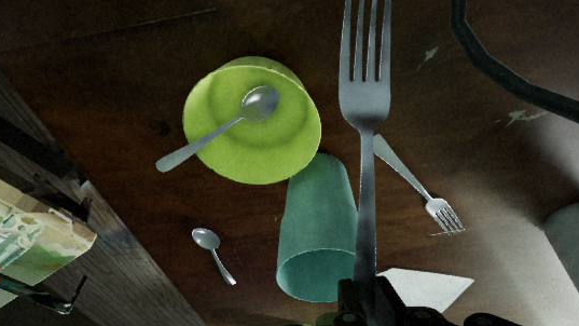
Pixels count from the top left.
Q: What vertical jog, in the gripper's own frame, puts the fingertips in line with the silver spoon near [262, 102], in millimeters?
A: up 110 millimeters
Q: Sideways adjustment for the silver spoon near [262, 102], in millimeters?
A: left 62 millimeters
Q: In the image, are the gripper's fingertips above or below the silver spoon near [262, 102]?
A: below
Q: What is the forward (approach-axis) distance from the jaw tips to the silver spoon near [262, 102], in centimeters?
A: 18.4 centimeters
